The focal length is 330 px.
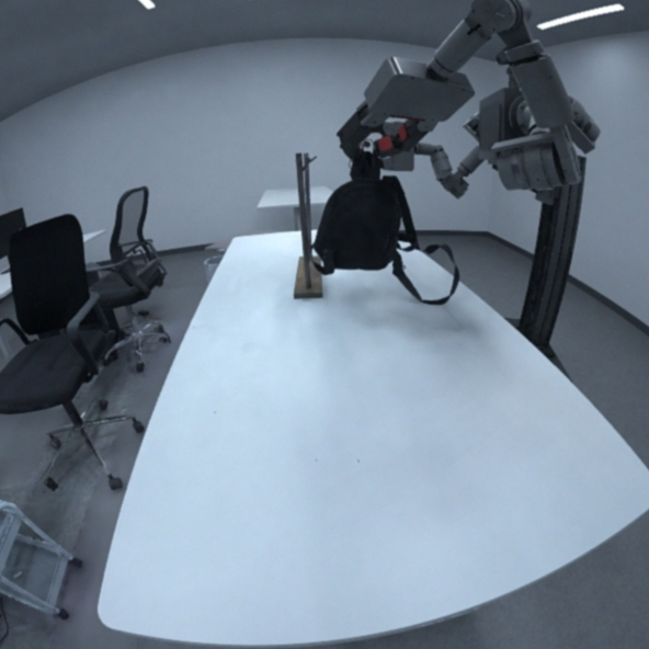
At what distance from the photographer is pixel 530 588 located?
2.334 feet

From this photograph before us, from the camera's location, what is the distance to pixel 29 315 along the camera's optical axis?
3.623 feet

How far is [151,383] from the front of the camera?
178.4cm

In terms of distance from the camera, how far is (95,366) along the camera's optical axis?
3.446 feet

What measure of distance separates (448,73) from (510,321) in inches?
52.23

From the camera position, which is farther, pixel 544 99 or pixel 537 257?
pixel 537 257

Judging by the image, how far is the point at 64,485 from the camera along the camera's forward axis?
42.72 inches

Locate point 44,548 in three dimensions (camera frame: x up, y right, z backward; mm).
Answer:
(-845, -1070, -736)

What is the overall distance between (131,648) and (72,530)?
1.887 ft

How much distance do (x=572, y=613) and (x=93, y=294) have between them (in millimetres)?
2152

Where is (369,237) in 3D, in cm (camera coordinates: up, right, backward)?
(20.7, 10.8, -76.9)

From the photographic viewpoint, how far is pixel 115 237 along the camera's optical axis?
5.071ft

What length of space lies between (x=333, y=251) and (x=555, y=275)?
35.37 inches

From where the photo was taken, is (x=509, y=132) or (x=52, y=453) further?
(x=52, y=453)

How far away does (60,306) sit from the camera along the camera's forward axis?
115.5 centimetres

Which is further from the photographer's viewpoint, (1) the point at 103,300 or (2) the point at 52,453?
(1) the point at 103,300

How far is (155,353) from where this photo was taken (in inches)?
81.45
